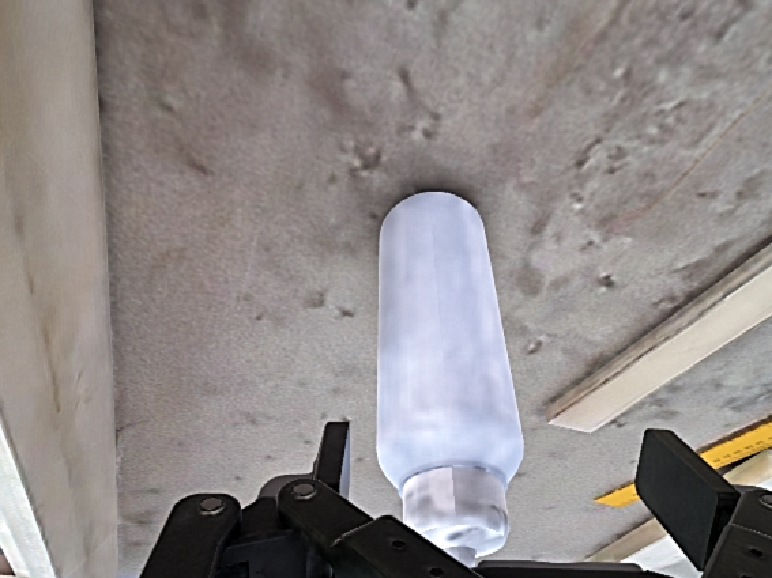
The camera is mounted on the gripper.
Left or right of the claw is pixel column 530, row 229?
A. right
B. left
A
Compute the x-y correction (tool frame, no approach) needed to point the gripper at the white bottle at column 462, row 333.
A. left by 0.004 m, up by 0.024 m
B. left by 0.004 m, down by 0.024 m
A
Please report the left/right offset of pixel column 390, row 416 from the gripper.
A. right by 0.031 m
B. left by 0.031 m
B
In the image, to point at pixel column 530, row 229, up or down for the end effector?
A. down
B. up
B
